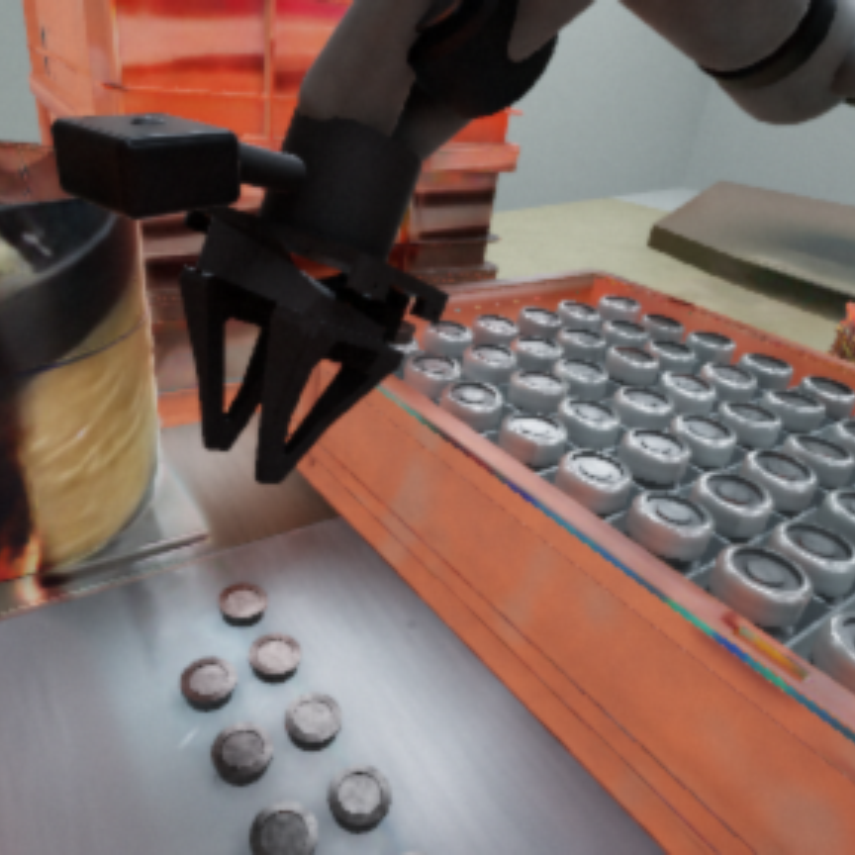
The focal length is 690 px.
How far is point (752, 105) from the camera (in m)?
0.378
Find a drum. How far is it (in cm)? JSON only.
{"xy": [19, 393], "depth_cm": 30.6}
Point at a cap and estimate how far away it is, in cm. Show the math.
Location: (366, 811)
Edge pixels: (326, 798), (391, 798)
Size in the image = 391 − 326 = 65 px
Real size ≈ 2.4 cm
Depth = focal length × real size ÷ size in the image = 690 × 2.4 ÷ 65 = 25.5 cm
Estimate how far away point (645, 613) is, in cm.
24.0
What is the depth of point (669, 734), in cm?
25.8
